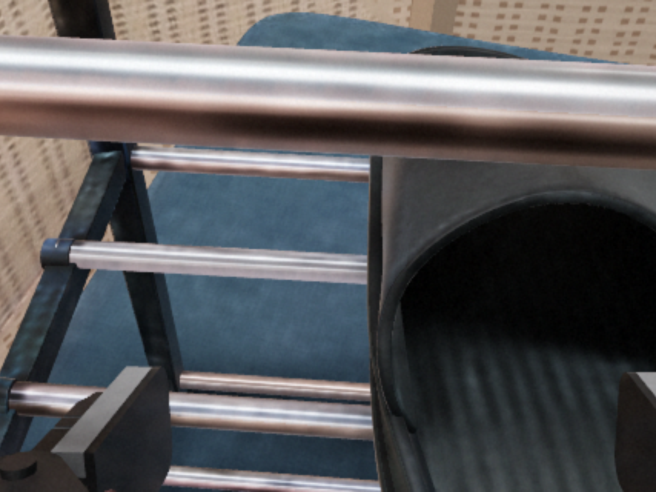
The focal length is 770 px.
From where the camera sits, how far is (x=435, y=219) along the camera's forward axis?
0.613 feet

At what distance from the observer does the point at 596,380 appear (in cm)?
21.3

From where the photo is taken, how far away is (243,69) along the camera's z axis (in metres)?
0.071

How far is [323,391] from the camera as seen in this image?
1.395 feet

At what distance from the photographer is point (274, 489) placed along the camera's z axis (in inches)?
14.88

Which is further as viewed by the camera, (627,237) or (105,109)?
(627,237)

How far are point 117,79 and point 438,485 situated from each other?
0.481 feet

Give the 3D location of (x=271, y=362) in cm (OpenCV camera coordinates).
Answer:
(-3.4, 7.0, 46.3)

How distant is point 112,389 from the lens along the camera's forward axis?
13.5 cm

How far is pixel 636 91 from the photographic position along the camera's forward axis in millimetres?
69

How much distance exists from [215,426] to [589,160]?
17.1cm

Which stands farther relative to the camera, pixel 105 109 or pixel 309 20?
pixel 309 20

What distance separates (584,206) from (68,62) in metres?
0.225

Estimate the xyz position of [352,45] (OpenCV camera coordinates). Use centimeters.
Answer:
(2.2, -18.0, 69.2)

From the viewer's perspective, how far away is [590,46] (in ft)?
3.922

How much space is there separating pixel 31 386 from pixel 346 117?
185 mm

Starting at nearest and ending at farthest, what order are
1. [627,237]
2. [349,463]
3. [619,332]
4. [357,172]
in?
[619,332] < [627,237] < [357,172] < [349,463]

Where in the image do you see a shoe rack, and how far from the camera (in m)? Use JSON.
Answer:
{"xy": [563, 129], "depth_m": 0.070}
